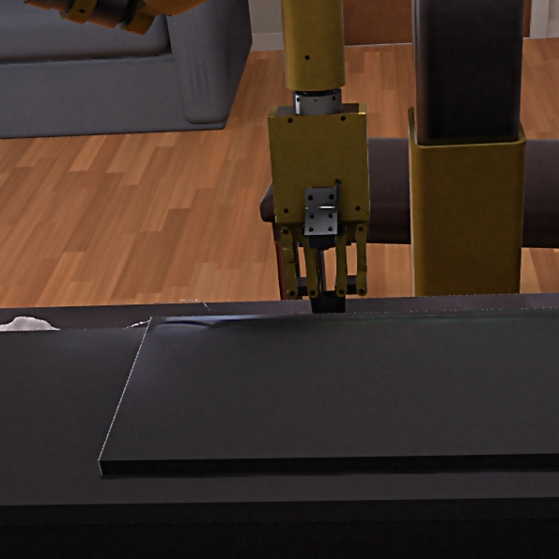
Query: From the camera, how far is the spot at pixel (486, 75) in metres?
Result: 1.30 m
Query: From the camera, how far is the spot at pixel (299, 159) in metres?
Result: 0.84 m
Query: How much distance separates the camera from the spot at pixel (405, 209) in metres?
Result: 1.80 m
Query: What's the distance to the spot at pixel (459, 276) from the camera position in metres?
Result: 1.45 m
Query: please estimate depth for the spot at pixel (496, 0)
In metres, please.
Result: 1.25 m
Query: Find the depth of the spot at pixel (508, 131). In metres, please.
Result: 1.34 m
